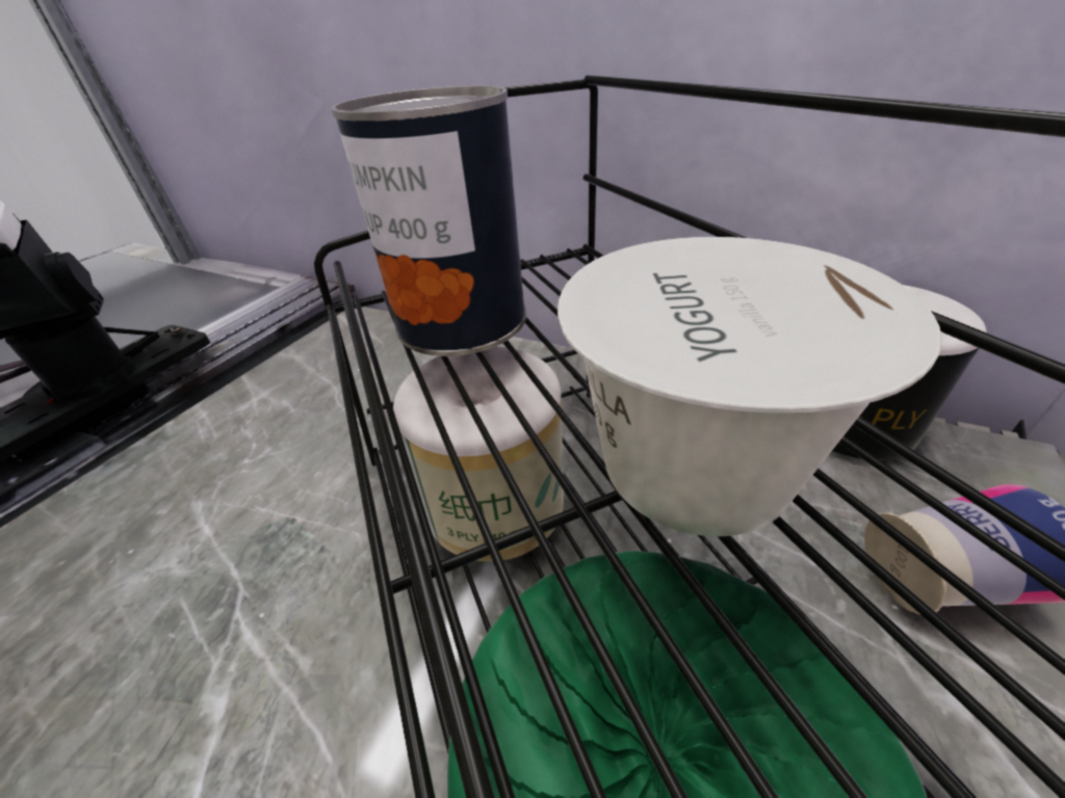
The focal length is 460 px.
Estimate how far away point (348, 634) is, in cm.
27.1
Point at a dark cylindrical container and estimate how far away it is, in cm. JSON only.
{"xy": [440, 164], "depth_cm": 18.3}
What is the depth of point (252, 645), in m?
0.269
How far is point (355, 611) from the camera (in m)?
0.282
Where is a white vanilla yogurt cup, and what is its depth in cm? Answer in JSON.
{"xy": [731, 400], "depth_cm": 9.5}
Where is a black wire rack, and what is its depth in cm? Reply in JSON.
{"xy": [417, 579], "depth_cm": 11.4}
